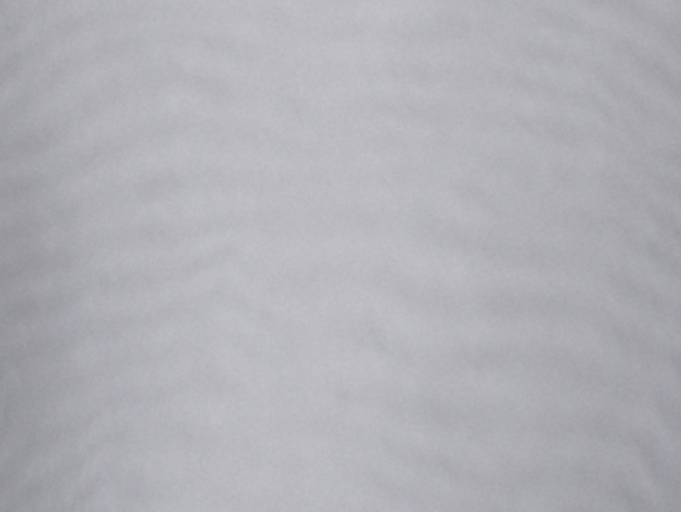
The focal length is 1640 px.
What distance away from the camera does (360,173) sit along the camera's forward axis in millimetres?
26

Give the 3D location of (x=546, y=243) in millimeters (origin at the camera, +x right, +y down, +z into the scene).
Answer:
(3, 0, 26)

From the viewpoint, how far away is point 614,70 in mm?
28

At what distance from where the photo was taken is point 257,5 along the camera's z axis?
0.028 metres

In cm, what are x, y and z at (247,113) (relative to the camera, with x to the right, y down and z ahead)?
(-0.1, -0.2, 2.7)

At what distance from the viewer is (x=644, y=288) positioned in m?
0.027

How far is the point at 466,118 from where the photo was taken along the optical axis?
27 mm

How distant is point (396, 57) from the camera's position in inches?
1.06

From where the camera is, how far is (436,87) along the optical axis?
0.088 feet

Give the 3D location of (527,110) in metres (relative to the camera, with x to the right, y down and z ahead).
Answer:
(0.003, -0.002, 0.027)

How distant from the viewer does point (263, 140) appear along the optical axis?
1.03 inches

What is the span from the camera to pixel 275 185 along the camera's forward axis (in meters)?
0.026
